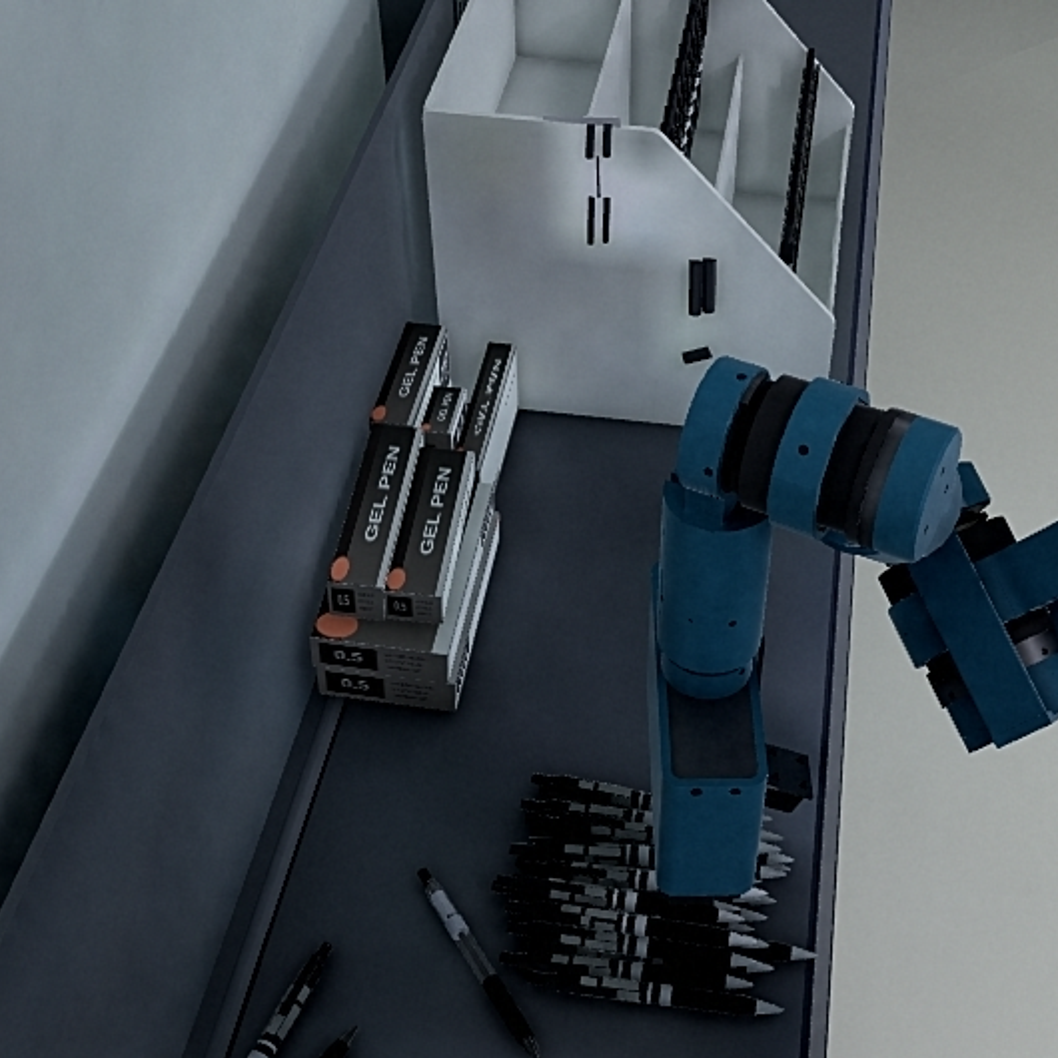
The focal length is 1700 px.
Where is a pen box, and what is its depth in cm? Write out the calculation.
Location: (440, 482)
Endpoints: (399, 528), (461, 541)
Size in pixels = sqrt((461 - 399)^2 + (541 - 528)^2) = 63 px
Physical size ≈ 4.1 cm
Distance from the camera = focal length * physical size / size in pixels = 1700 * 4.1 / 63 = 110.6 cm
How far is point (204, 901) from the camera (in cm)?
92.4
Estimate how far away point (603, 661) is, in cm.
111.8
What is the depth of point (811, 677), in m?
1.112
